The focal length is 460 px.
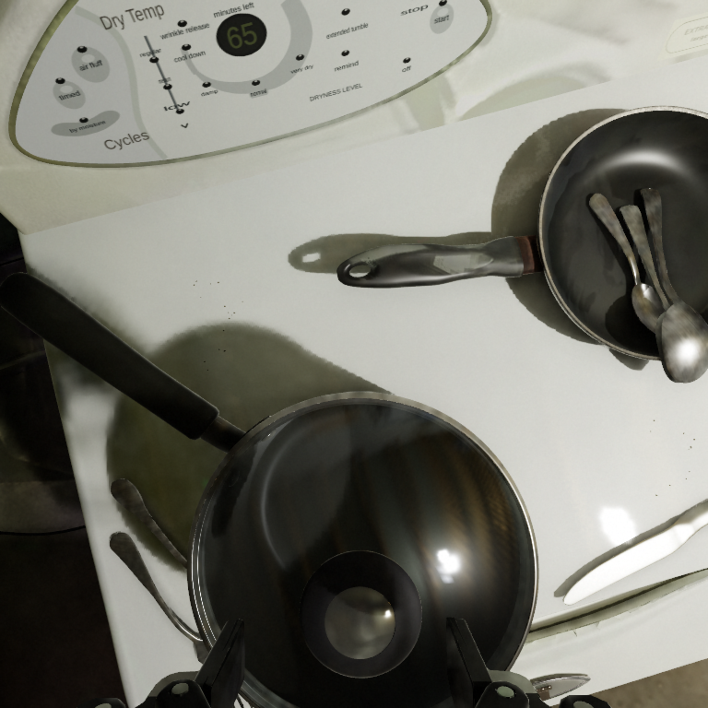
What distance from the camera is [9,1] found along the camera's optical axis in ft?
0.883

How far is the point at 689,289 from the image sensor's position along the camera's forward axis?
0.388 m

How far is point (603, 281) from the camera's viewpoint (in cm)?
38.8

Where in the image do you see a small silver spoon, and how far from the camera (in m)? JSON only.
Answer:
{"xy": [650, 310], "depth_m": 0.385}

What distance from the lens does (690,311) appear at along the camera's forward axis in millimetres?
351

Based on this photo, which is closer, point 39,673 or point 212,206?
point 212,206

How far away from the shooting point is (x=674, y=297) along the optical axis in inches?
14.22

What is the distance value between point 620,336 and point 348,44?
0.313 metres

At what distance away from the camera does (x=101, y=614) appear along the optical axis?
1252 millimetres

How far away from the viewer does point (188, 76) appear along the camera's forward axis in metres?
0.317

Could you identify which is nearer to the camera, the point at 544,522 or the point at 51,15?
the point at 51,15

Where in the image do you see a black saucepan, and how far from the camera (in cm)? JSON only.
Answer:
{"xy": [200, 422], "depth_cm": 26.3}

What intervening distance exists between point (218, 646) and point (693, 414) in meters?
0.408

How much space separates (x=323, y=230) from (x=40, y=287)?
21.6 cm

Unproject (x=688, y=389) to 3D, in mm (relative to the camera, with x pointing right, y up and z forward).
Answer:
(283, -30, 386)

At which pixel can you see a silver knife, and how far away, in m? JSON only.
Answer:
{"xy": [637, 562], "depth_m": 0.369}

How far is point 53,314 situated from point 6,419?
1.336 metres

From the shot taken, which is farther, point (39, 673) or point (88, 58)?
point (39, 673)

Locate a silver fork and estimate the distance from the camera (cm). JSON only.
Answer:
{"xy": [131, 557], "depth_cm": 36.9}

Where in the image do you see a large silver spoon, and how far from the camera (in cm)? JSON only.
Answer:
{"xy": [681, 336], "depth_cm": 34.1}

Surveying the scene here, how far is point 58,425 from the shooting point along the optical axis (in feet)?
4.217

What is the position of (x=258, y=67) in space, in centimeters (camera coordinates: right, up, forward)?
(-6.8, 20.3, 32.3)
